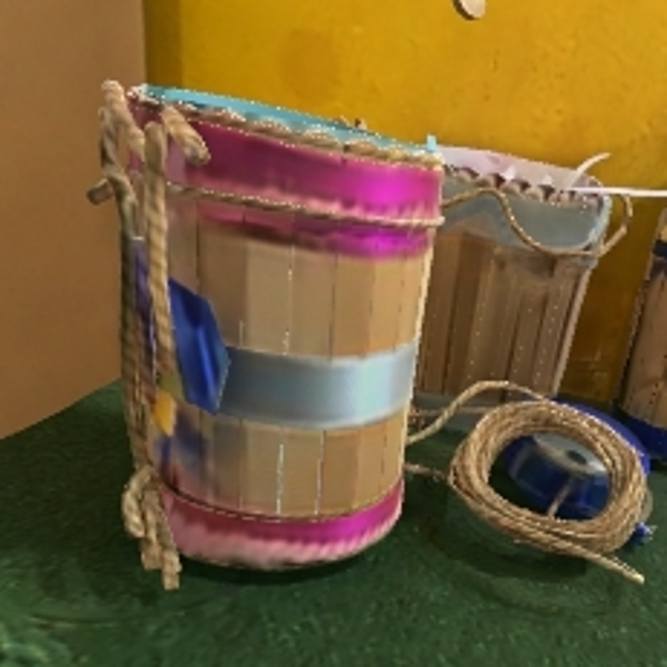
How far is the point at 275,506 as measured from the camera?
0.560ft

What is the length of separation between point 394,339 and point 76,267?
29.4 centimetres

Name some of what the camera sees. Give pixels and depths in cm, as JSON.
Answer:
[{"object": "brown twine coil", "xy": [535, 411], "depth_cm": 22.1}, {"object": "teal-lined stick cup", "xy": [246, 336], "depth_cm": 15.7}]

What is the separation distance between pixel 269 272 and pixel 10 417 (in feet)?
1.245

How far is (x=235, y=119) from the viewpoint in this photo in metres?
0.143

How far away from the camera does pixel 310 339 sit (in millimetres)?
157

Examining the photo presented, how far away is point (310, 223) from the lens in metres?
0.149

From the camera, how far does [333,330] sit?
0.516 ft

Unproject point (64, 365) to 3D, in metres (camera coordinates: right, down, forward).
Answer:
(-0.161, 0.030, 0.436)

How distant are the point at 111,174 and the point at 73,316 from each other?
0.287 metres

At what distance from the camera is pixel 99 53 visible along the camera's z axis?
1.233 feet

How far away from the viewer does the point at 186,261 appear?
6.21 inches

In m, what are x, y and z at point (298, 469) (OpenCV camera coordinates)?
(-0.008, 0.039, 0.168)

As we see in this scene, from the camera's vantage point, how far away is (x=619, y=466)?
0.637 ft

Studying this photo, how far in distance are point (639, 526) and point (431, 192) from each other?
146 millimetres
